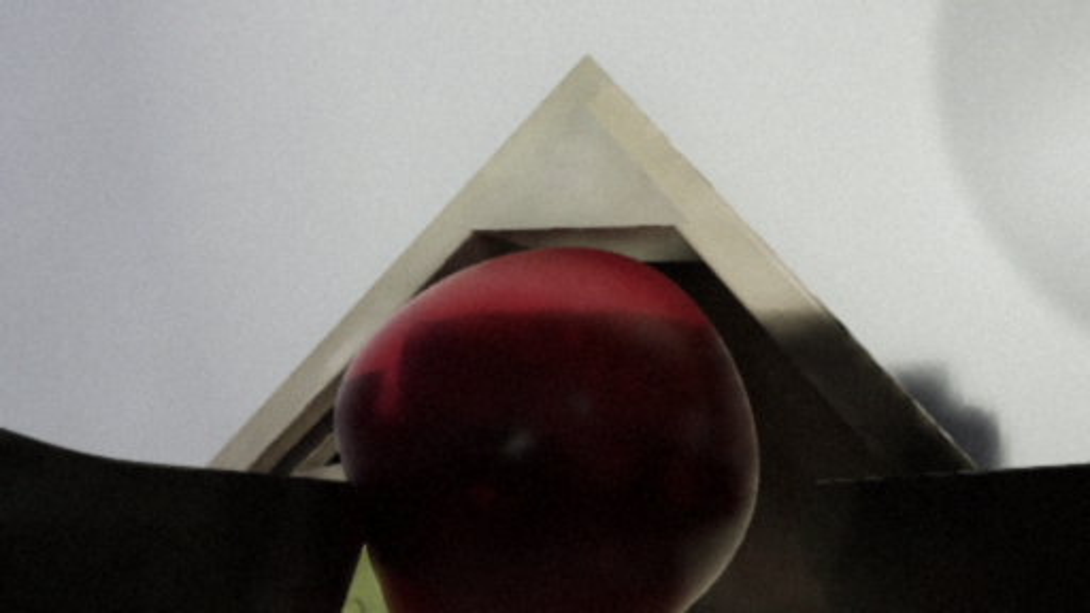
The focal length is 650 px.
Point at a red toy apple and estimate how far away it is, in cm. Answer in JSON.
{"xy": [592, 405], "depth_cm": 9.3}
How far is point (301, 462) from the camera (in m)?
0.173
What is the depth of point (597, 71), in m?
0.119
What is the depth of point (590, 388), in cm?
9.4
